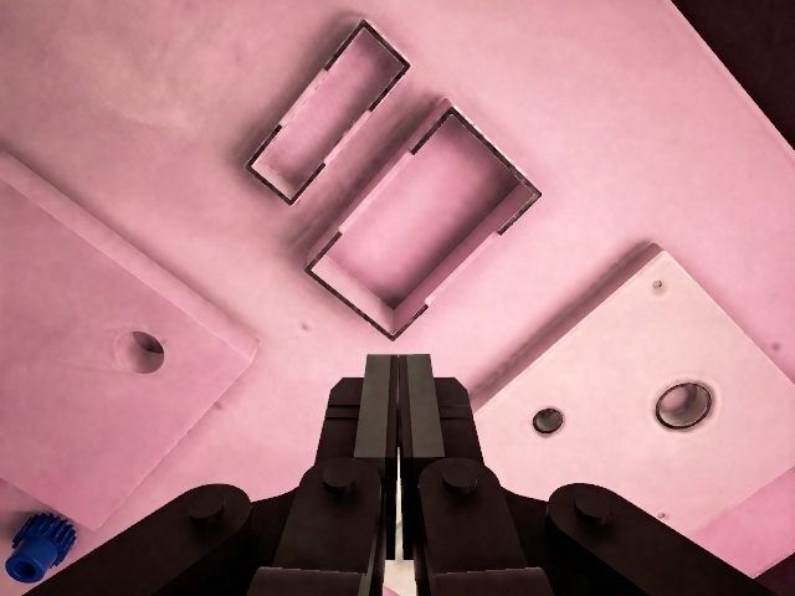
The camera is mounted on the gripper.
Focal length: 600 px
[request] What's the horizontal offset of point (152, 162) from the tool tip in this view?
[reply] left: 7.8 centimeters
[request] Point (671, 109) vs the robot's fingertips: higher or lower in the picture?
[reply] higher
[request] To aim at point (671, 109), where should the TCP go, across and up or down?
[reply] right: 8.4 centimeters, up: 5.2 centimeters
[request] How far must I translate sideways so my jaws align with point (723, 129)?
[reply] right: 10.2 centimeters
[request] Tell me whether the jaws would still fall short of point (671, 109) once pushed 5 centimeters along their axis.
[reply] yes
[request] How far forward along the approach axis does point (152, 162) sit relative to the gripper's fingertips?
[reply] about 8.5 centimeters
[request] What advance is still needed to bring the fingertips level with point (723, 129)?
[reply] about 8.5 centimeters
